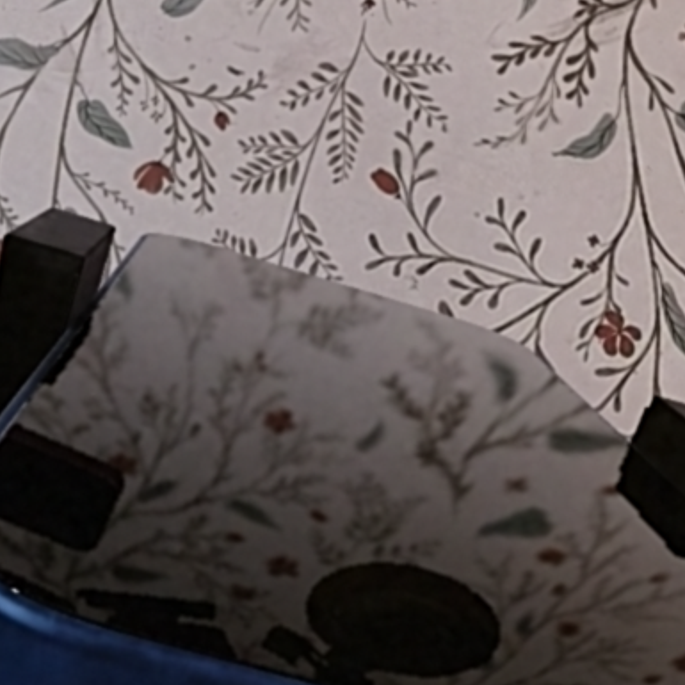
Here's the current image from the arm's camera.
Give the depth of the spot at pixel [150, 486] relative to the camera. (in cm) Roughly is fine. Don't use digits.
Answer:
seven centimetres
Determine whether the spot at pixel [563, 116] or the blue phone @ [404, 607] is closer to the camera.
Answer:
the blue phone @ [404, 607]
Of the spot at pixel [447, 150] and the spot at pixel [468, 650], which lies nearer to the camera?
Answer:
the spot at pixel [468, 650]
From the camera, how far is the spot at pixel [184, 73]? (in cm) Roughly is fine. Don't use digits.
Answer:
thirty-eight centimetres
